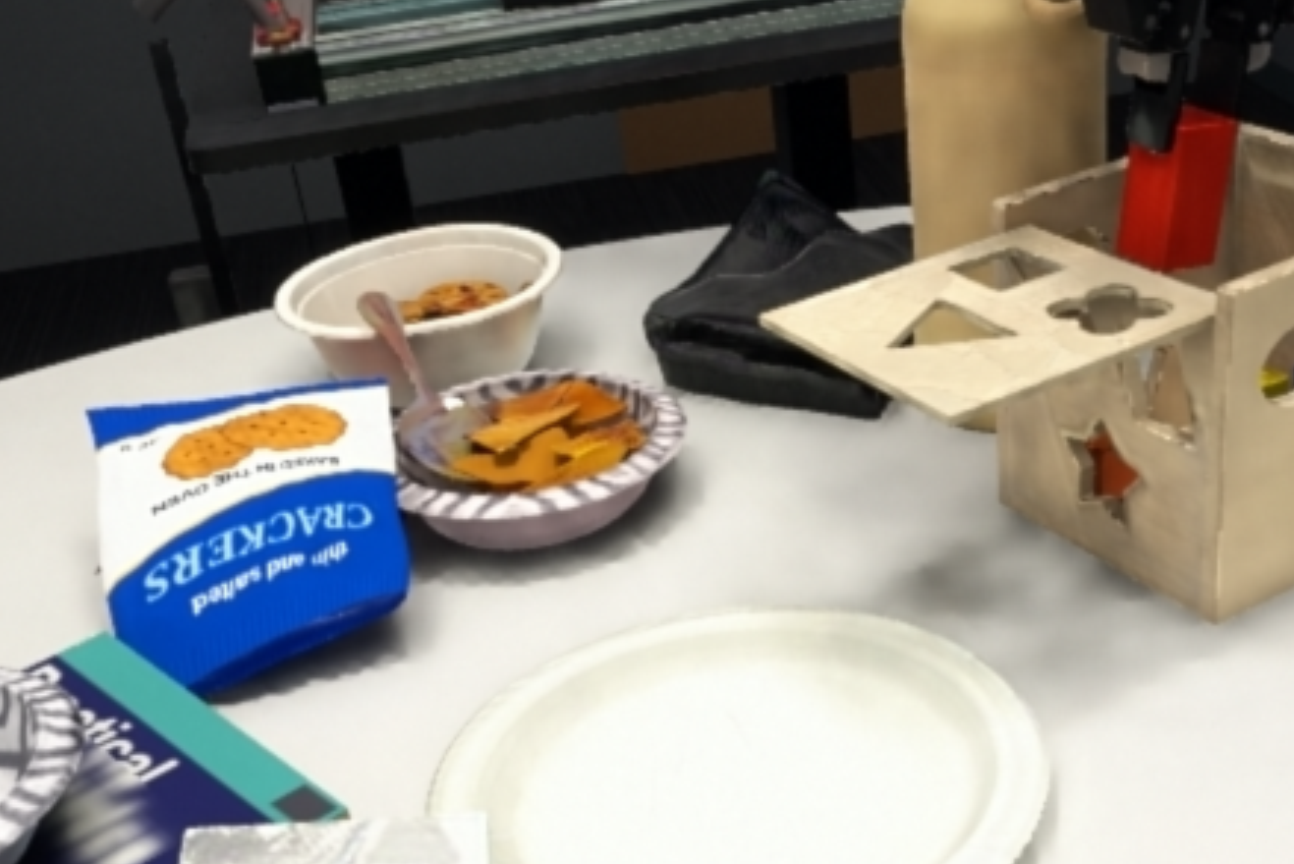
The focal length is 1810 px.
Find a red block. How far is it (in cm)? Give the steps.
Position in the image: (1195, 172)
Opposite edges: (1126, 180), (1225, 197)
Apparent size = sqrt((1225 - 1126)^2 + (197 - 180)^2) = 100 px
Physical size: about 3.9 cm
Depth = focal length * physical size / apparent size = 1810 * 3.9 / 100 = 70.6 cm
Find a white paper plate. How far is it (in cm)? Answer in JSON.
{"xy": [700, 782], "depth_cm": 66.4}
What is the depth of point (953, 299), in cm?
69.4
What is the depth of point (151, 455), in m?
0.809
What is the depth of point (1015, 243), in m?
0.736
